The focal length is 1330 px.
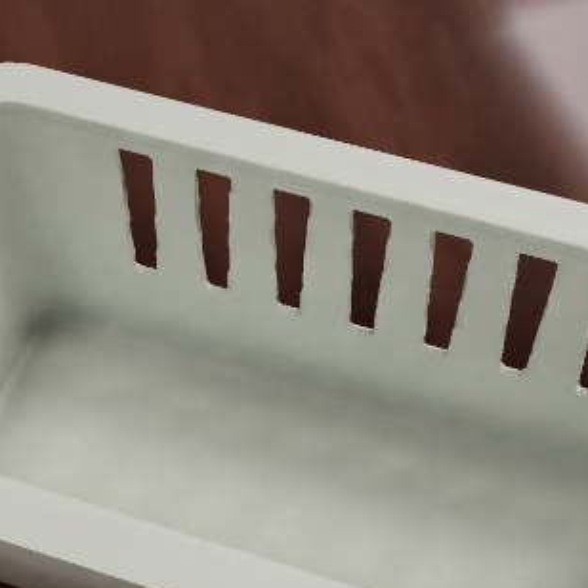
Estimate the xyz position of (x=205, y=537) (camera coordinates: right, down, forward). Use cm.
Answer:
(-1.6, 4.3, 23.3)

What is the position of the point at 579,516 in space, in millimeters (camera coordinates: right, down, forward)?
(51, 40, 235)

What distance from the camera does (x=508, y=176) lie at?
0.29m

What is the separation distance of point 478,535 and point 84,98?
10.1cm

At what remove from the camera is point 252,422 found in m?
0.25

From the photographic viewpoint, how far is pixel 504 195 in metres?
0.21

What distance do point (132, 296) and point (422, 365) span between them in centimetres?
5.7

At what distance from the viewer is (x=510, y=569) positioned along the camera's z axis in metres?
0.23

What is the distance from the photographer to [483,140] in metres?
0.29

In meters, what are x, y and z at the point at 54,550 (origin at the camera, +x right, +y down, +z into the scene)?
(-0.032, 0.034, 0.174)

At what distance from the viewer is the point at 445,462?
0.24 meters

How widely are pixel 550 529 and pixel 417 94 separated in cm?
11.1

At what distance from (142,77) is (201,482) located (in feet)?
0.35

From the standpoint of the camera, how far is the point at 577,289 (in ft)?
0.69

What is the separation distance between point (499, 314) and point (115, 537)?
79 millimetres

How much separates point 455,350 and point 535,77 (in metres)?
0.10

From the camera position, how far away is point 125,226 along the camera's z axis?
0.776 feet

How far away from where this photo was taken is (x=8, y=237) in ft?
0.80
